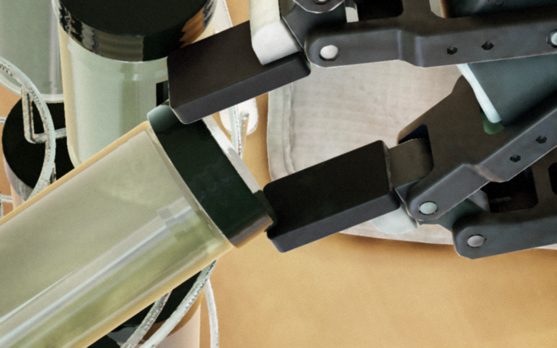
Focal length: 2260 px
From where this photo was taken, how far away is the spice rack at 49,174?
The depth is 0.637 m.
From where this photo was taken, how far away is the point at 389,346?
The depth is 0.806 m.
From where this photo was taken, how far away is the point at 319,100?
The depth is 0.839 m.
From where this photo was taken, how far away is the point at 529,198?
The depth is 0.630 m.
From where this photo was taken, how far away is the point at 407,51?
The depth is 0.564 m.
